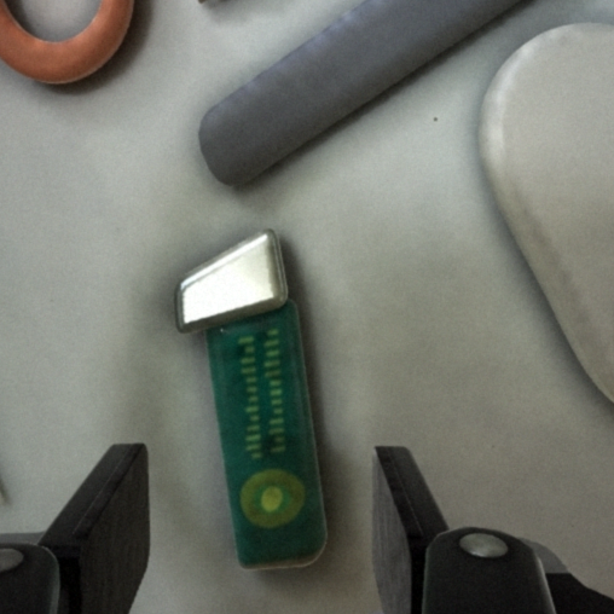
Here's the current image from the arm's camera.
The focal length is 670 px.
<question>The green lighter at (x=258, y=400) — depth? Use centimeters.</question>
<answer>About 17 centimeters</answer>
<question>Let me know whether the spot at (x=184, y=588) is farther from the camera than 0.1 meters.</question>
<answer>Yes</answer>
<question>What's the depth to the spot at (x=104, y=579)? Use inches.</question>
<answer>About 4 inches</answer>
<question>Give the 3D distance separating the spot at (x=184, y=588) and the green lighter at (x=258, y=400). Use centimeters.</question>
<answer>About 6 centimeters</answer>
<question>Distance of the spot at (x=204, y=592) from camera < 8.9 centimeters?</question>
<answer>No</answer>
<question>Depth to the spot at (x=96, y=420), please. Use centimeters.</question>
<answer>About 18 centimeters</answer>
